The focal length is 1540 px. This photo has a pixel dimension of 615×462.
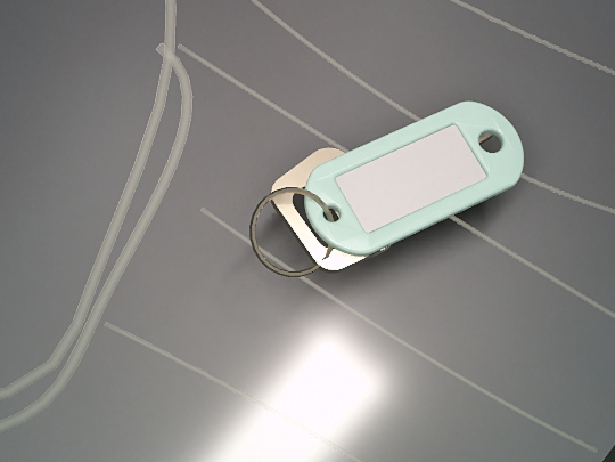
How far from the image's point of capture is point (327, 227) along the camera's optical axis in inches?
12.18

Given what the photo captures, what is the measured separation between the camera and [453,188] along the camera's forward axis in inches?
12.52

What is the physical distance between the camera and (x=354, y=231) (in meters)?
0.310

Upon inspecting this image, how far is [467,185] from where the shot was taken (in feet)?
1.046

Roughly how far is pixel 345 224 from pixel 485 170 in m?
0.033

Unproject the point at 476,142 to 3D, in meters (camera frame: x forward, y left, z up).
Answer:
(0.322, -0.035, 0.019)

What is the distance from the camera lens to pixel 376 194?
1.032 ft

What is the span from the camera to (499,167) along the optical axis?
12.64 inches

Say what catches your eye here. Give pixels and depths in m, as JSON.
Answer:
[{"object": "pale green key tag", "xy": [425, 172], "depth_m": 0.318}]

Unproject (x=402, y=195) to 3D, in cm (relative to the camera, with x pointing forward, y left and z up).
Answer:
(31.5, -1.9, 0.7)

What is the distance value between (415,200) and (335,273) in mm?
23

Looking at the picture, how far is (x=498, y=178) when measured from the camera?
12.59 inches

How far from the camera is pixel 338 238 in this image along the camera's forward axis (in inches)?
12.16
